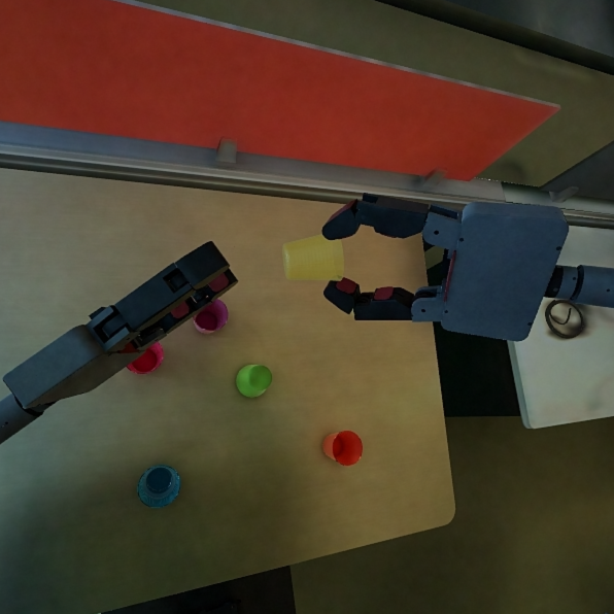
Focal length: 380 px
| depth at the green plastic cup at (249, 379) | 818 mm |
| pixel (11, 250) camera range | 803 mm |
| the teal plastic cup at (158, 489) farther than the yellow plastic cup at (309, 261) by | 176 mm |
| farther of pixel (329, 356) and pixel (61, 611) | pixel (329, 356) |
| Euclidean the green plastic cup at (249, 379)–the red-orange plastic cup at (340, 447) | 301 mm |
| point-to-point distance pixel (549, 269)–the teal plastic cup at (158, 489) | 762 mm |
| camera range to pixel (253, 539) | 808 mm |
